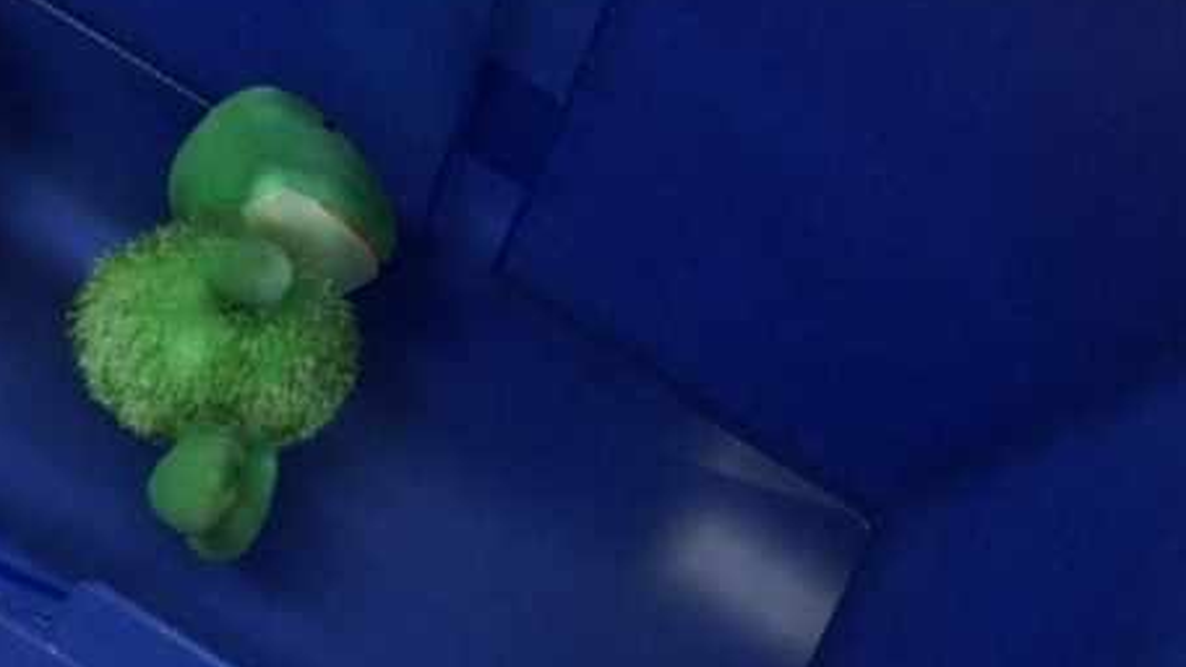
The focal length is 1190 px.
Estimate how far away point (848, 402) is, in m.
0.212
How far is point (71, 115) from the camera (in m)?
0.227
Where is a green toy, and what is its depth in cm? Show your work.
Position in the image: (301, 207)
Endpoints: (148, 437), (348, 140)
Size in pixels = sqrt((348 - 148)^2 + (437 - 140)^2) = 358 px
Physical size: about 5.9 cm
Depth = focal length * physical size / size in pixels = 1190 * 5.9 / 358 = 19.6 cm
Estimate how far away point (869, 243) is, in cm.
18.2
